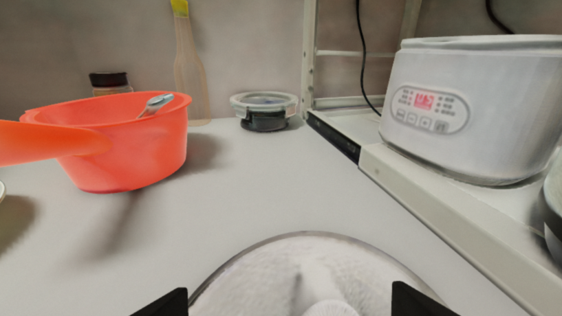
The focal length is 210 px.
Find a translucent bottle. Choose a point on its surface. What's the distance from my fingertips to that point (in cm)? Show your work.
Where the fingertips would meet: pixel (288, 304), depth ≈ 6.4 cm
Translucent bottle: pixel (195, 73), depth ≈ 42.4 cm
Forward = object depth − fingertip depth = 42.4 − 6.4 = 36.0 cm
Right of the fingertips ≈ -20.3 cm
Down from the fingertips ≈ -17.3 cm
Total distance = √(forward² + right² + down²) = √(36.0² + (-20.3)² + (-17.3)²) = 44.8 cm
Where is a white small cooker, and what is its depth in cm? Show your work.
Location: (474, 112)
Edge pixels: (498, 35), (499, 185)
Span in pixels = √((499 − 498)² + (185 − 35)²) = 150 px
Physical span ≈ 14.5 cm
Depth = focal length × physical span / span in pixels = 210 × 14.5 / 150 = 20.3 cm
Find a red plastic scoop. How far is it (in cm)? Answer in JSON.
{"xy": [91, 128], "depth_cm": 20.9}
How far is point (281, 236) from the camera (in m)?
0.16
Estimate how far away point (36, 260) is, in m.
0.17
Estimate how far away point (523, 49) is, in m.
0.17
